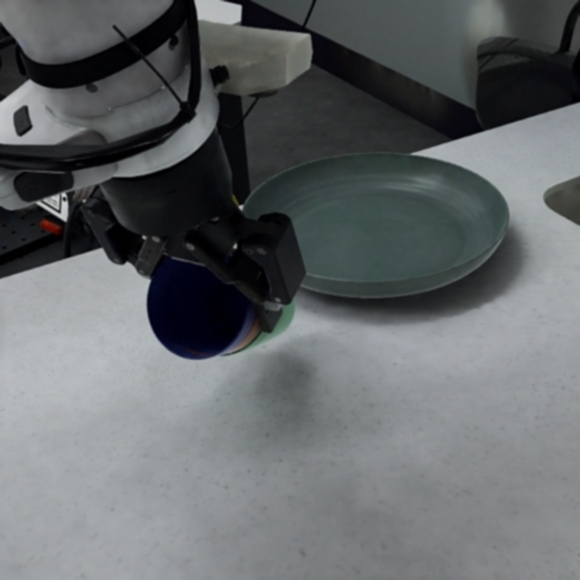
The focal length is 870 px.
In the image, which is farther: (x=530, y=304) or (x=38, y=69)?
(x=530, y=304)

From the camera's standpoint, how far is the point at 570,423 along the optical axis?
61.6 centimetres

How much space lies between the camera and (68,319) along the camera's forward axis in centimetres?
76.2

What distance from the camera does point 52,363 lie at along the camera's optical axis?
0.710 metres

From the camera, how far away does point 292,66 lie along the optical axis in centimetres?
50.4

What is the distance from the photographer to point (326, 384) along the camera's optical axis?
66.8cm

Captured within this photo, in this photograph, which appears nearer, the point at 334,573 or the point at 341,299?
the point at 334,573

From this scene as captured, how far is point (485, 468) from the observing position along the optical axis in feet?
1.920

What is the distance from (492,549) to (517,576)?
2.3cm

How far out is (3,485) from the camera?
0.599 metres

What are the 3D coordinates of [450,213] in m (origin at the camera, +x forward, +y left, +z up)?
(0.865, -0.160, 0.076)

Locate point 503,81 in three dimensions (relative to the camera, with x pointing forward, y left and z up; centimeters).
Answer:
(220.8, -54.0, 52.9)

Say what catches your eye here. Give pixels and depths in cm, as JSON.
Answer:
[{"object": "grey-green plate", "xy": [405, 221], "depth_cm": 85.4}]

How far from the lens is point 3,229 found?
1.049 metres

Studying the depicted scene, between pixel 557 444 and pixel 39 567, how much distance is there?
351 millimetres

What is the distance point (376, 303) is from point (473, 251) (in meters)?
0.114

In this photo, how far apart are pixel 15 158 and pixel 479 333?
41.5 cm

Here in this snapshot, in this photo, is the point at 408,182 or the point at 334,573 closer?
the point at 334,573
